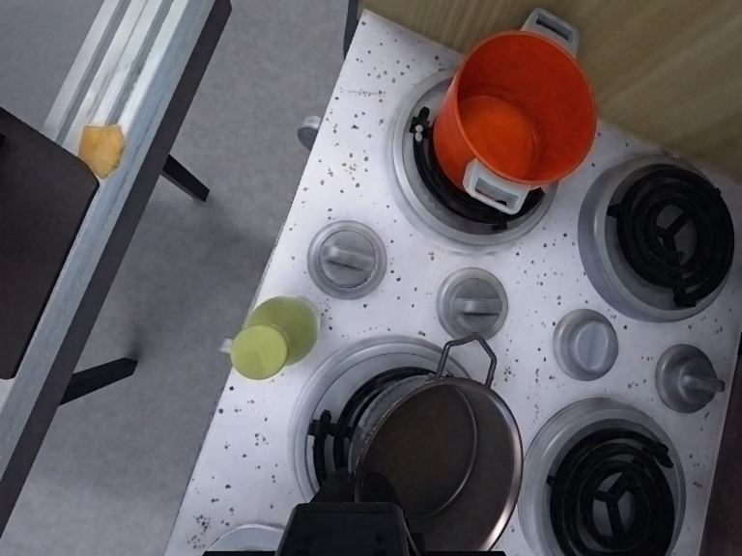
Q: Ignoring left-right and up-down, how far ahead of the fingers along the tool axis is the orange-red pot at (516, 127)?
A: I'd say 0.048 m.
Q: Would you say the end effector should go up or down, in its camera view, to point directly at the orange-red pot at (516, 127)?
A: It's up.
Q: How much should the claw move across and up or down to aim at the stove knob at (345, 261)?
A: The move is 0.010 m to the left and 0.113 m up.
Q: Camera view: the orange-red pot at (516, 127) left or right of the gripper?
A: My answer: right.
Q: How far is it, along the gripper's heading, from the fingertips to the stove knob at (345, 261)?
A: Roughly 0.035 m.
